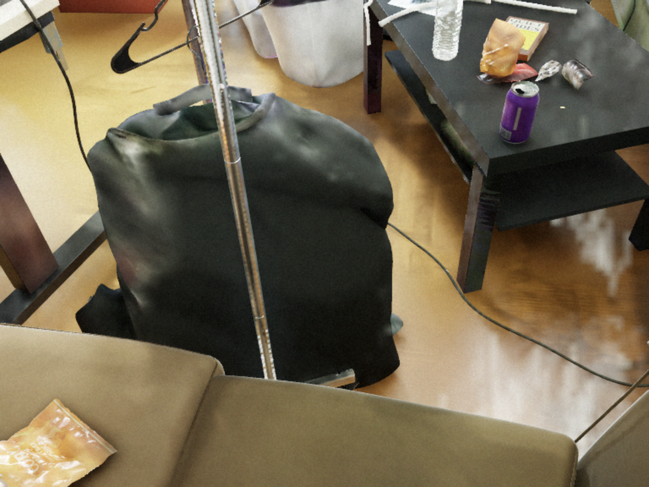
From the camera, how far is the clothes rack at (210,52)? (in m) Answer in a sentence. Answer: The depth at the clothes rack at (210,52) is 0.74 meters.
The red wrapper at (518,73) is it farther from camera than the purple soda can at (515,102)? (Y/N) Answer: Y.
Determine the distance from the purple soda can at (515,102) to the clear water bottle at (447,21). (in m) Answer in a sentence. Answer: The purple soda can at (515,102) and the clear water bottle at (447,21) sit about 0.36 meters from each other.
What's the length of the vector from the clothes rack at (210,52) to the red wrapper at (518,73)? (in m) Answer in a sentence. Answer: The distance from the clothes rack at (210,52) to the red wrapper at (518,73) is 0.98 meters.
Looking at this photo, would you say the black coat hanger at (122,58) is nearer to the camera than the orange snack bag at (499,43)? (Y/N) Answer: Y.
I'd like the distance from the camera to the clear water bottle at (447,21). (in m) Answer in a sentence. Answer: The distance between the lens and the clear water bottle at (447,21) is 1.49 meters.
Say whether the spot at pixel (122,288) is located less than 1.7 meters from the camera that shot this. (Y/N) Answer: Y.
The spot at pixel (257,123) or the spot at pixel (637,202): which one is farther away from the camera? Answer in a sentence. Answer: Of the spot at pixel (257,123) and the spot at pixel (637,202), the more remote from the camera is the spot at pixel (637,202).
